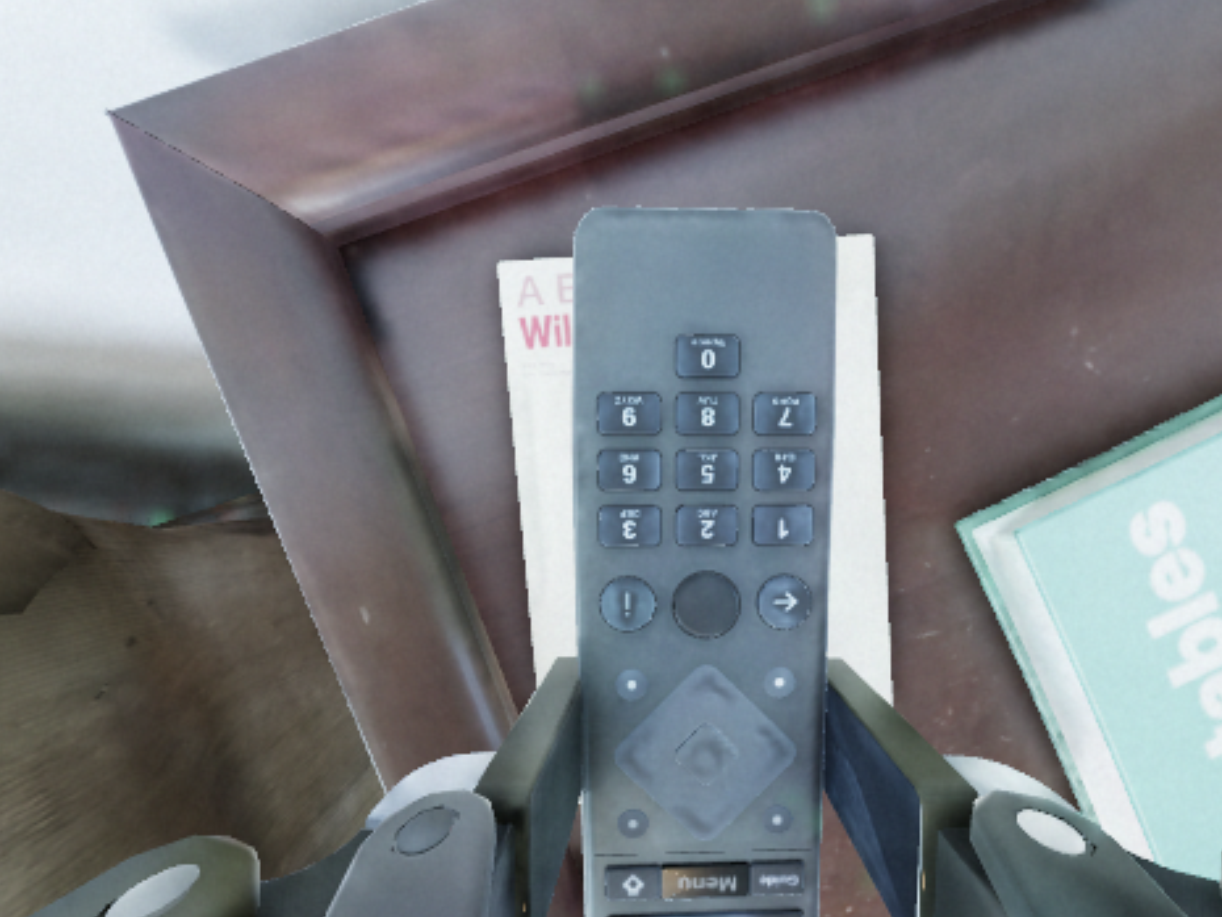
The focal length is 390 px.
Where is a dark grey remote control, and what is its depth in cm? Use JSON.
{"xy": [671, 784], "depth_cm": 6.9}
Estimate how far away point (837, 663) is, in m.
0.08
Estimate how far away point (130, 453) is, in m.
0.36
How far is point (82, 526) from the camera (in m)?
0.25
